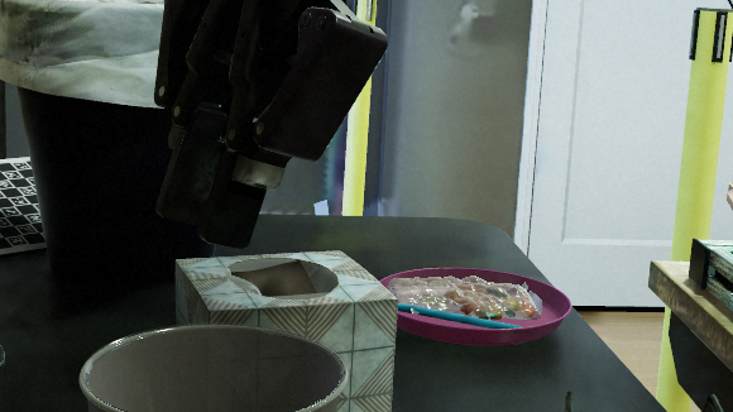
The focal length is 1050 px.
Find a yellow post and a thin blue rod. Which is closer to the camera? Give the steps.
Yellow post: at (698, 121), depth ≈ 183.6 cm
Thin blue rod: at (469, 321), depth ≈ 94.4 cm
Comparison: 94.4 < 183.6
Closer: thin blue rod
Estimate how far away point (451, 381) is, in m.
0.844
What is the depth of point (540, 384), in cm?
84.6
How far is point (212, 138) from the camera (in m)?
0.460
